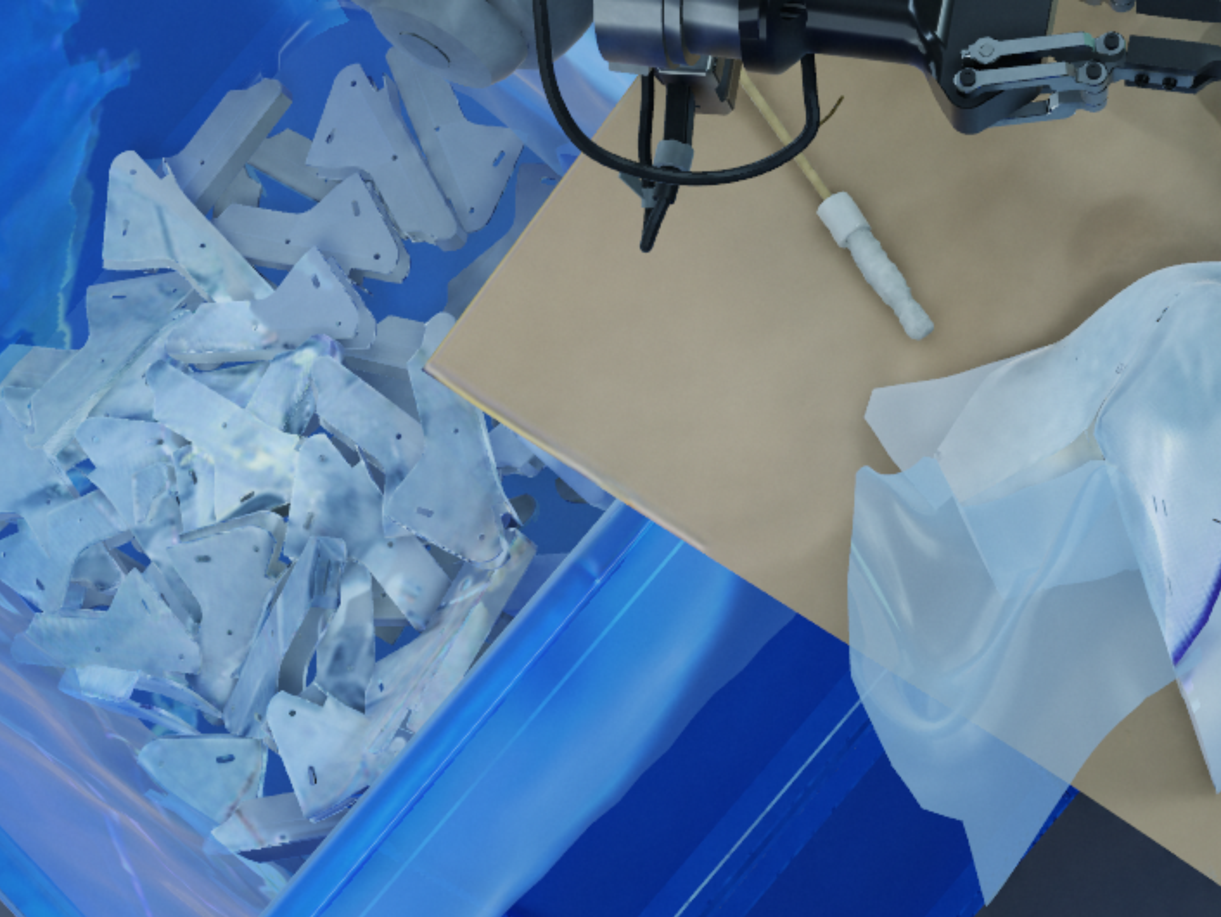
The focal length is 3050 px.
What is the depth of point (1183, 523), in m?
1.174
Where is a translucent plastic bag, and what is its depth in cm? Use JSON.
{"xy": [964, 660], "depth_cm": 124.2}
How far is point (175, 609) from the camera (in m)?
1.845
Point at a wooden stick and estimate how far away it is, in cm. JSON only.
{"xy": [886, 274], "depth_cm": 136.1}
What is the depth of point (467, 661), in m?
1.723
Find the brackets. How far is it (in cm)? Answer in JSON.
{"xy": [225, 301], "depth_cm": 191.8}
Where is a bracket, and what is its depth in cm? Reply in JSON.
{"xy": [298, 601], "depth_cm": 174.3}
